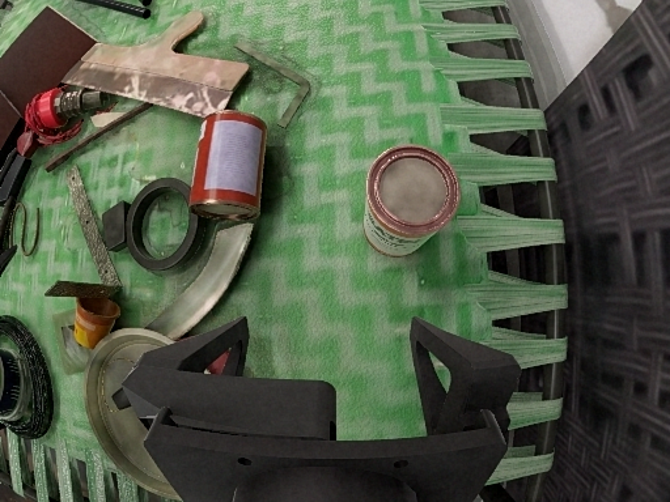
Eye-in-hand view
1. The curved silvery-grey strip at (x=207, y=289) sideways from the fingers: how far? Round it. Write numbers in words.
left fourteen centimetres
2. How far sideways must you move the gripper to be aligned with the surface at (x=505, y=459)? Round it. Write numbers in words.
right twenty centimetres
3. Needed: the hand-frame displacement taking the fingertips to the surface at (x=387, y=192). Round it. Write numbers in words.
right four centimetres, up six centimetres and forward eight centimetres
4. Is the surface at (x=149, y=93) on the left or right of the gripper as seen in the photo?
left
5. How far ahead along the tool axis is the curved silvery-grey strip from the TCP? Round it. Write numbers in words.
fifteen centimetres
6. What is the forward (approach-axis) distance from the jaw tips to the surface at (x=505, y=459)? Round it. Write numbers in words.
four centimetres
